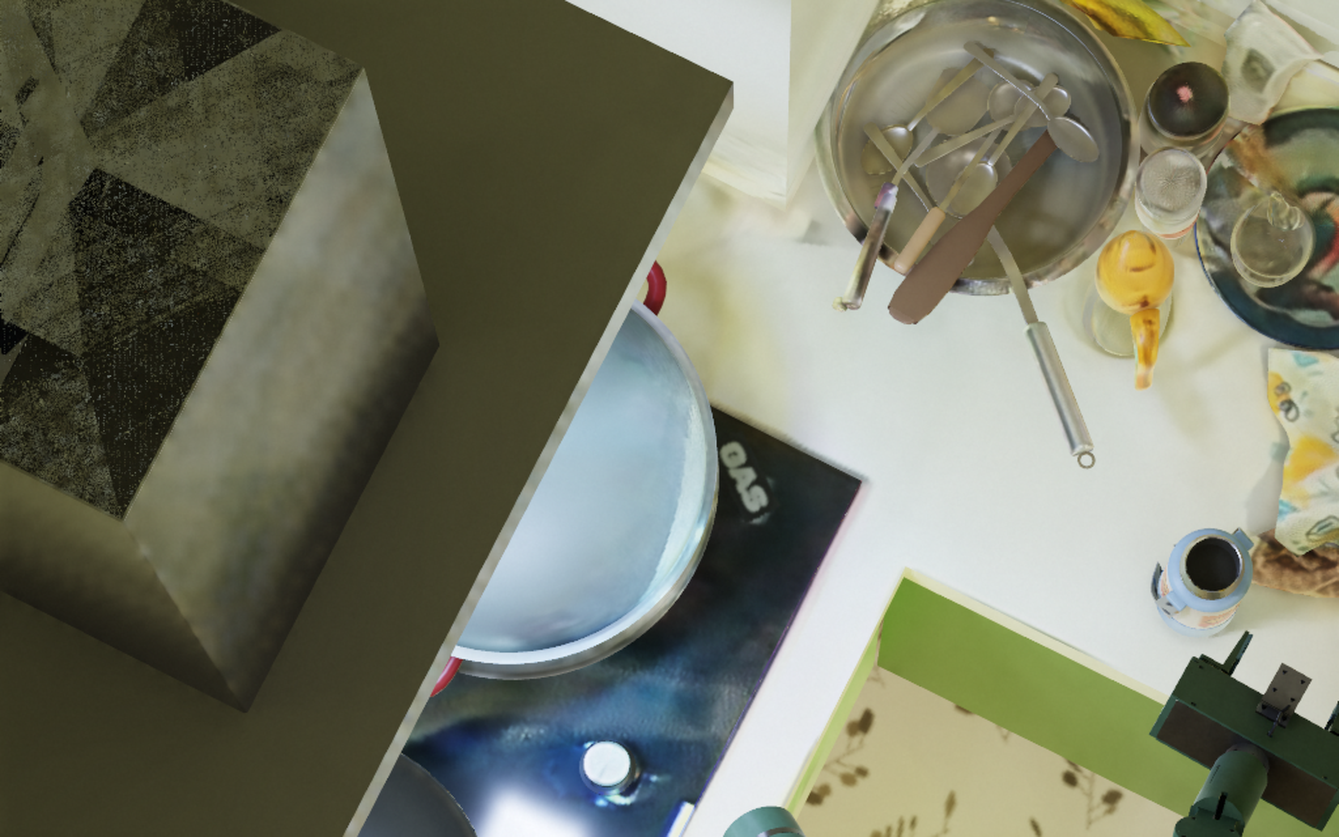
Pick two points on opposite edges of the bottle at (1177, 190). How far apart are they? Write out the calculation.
Actual size ≈ 5.9 cm
Edge pixels: (1135, 190), (1205, 190)
Size in pixels = 1205 - 1135 = 70 px
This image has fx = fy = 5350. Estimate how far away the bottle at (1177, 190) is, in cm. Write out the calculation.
Distance from the camera = focal length × actual size / size in pixels = 5350 × 5.9 / 70 = 450.9 cm
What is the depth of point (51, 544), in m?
3.116
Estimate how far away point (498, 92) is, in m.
3.615
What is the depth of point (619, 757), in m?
4.490
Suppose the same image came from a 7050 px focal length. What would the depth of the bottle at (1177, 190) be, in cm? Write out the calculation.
Distance from the camera = focal length × actual size / size in pixels = 7050 × 5.9 / 70 = 594.2 cm
